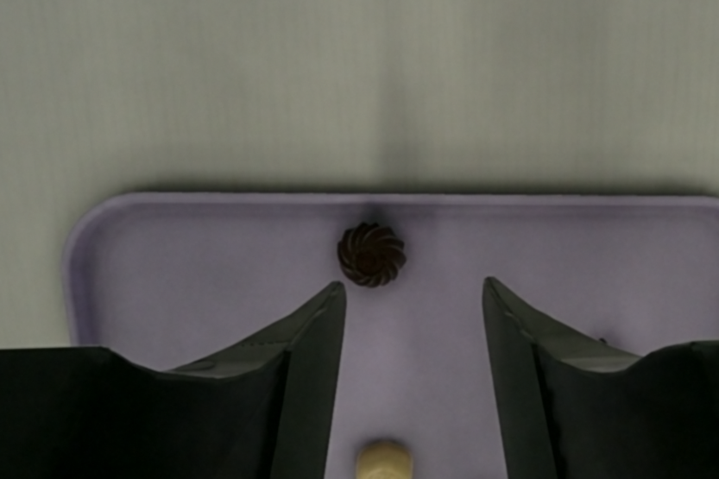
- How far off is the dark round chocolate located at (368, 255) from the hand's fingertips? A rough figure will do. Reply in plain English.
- The separation between the fingertips and the dark round chocolate located at (368, 255) measures 4 centimeters.
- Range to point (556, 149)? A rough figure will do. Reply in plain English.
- Relative to the camera, point (556, 149) sits at a depth of 20 centimeters.
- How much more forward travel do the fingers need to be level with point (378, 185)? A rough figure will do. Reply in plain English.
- Moving straight along its axis, the tool tip reaches the level of point (378, 185) after 7 centimeters.
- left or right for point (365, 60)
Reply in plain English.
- Relative to the gripper, point (365, 60) is on the left.
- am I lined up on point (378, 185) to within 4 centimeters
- Yes.
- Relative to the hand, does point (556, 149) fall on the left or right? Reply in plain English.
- To center on point (556, 149), the arm must translate right.
